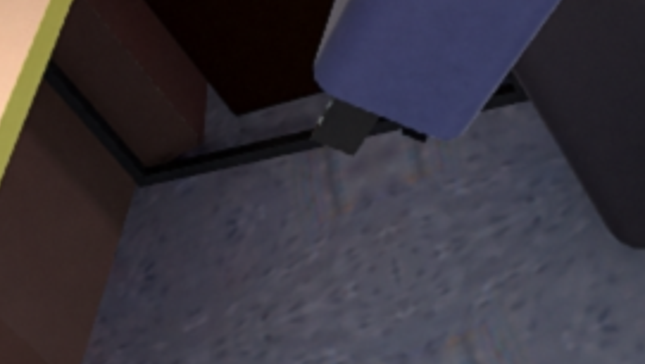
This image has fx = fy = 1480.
lens-to-surface at (234, 20) distance: 6.2 feet
the surface at (239, 155) depth: 6.4 feet
distance from camera to the surface at (65, 224): 6.2 feet
nearest pick (the surface at (441, 3), the surface at (255, 96)): the surface at (441, 3)
